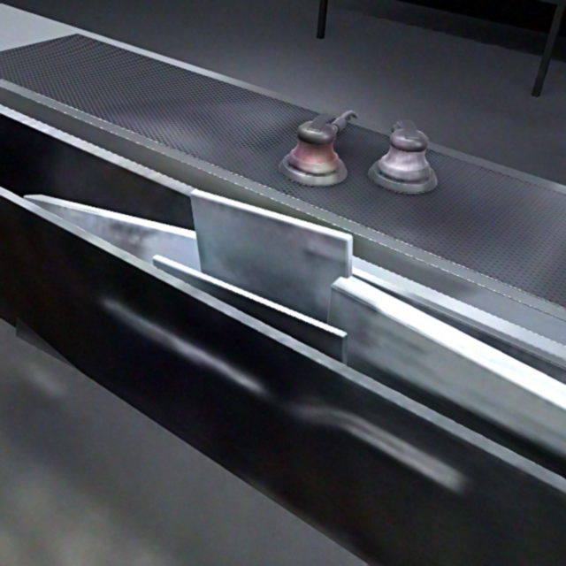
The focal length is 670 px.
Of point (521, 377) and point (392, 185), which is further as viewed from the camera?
point (392, 185)

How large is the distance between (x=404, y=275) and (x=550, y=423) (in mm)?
537

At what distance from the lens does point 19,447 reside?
0.663m

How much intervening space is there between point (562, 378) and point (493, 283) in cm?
45.2

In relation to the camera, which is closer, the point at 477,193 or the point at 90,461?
the point at 90,461

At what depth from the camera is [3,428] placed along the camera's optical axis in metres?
0.682

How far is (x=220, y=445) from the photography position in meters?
0.644

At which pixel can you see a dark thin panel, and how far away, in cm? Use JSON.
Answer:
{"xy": [318, 333], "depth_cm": 51.1}

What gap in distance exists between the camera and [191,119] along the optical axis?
1.364 m

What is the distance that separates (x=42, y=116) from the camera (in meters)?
1.330

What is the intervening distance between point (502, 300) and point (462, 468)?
50.1 cm

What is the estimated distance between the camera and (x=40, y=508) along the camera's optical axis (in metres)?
0.609

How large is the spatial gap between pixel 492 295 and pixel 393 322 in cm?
50.7

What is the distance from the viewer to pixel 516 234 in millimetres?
1069

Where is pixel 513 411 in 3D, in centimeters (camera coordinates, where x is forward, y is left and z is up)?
(44.3, -15.3, -8.5)

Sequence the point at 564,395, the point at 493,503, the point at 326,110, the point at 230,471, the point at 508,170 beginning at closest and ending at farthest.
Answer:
the point at 564,395 < the point at 493,503 < the point at 230,471 < the point at 508,170 < the point at 326,110

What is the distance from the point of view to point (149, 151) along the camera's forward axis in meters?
1.230

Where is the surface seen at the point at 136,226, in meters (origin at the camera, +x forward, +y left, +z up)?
(0.689, 0.151, 0.058)
